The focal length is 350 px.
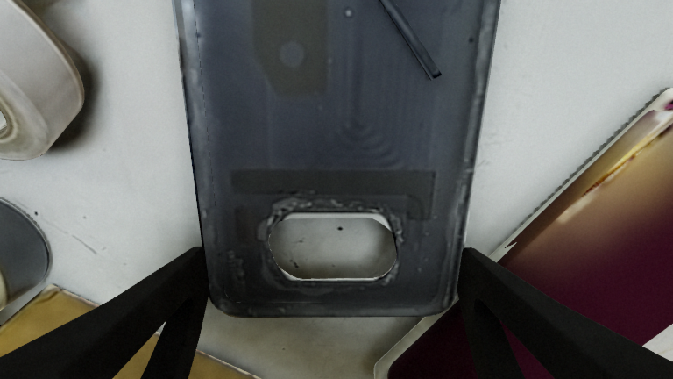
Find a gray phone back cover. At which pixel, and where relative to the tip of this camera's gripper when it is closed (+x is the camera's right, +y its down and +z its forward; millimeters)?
(336,126), offset (1, -40, -14)

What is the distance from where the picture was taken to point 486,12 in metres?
0.09

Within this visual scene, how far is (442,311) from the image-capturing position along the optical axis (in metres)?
0.11

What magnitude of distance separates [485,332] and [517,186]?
56 millimetres

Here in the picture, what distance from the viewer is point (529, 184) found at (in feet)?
0.41

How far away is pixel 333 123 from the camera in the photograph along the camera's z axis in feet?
0.31

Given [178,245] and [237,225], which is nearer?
[237,225]

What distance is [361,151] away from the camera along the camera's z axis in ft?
0.32

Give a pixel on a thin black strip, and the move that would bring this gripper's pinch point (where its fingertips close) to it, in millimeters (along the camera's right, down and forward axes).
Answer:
(394,15), offset (15, -65, -24)

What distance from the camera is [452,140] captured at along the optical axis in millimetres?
97

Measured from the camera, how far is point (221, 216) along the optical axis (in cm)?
10.3

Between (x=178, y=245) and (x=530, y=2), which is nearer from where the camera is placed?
(x=530, y=2)

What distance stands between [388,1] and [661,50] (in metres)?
0.09

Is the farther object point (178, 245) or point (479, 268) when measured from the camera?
point (178, 245)

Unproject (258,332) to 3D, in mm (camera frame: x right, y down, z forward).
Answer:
(-33, 60, 146)

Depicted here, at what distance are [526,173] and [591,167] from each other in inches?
0.78

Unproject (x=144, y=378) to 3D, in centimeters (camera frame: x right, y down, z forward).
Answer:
(-4.7, 4.7, 8.6)

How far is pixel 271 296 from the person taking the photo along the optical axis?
0.368 feet
